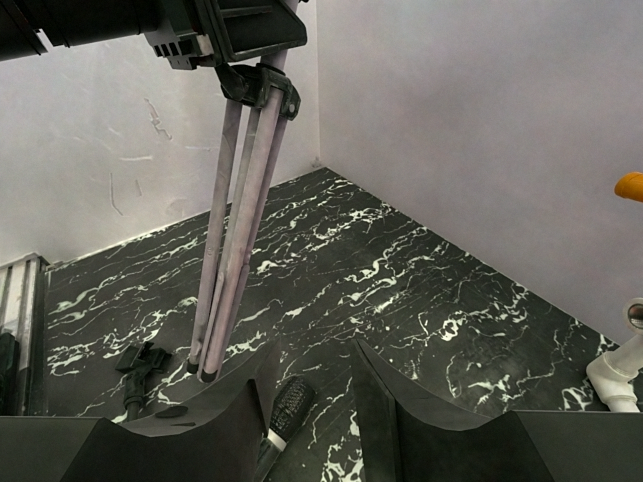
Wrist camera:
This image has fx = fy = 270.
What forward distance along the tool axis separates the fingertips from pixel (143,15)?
4.5 inches
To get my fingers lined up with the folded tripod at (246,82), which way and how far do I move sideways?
left 2.1 inches
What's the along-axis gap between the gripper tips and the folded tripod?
6.2 inches
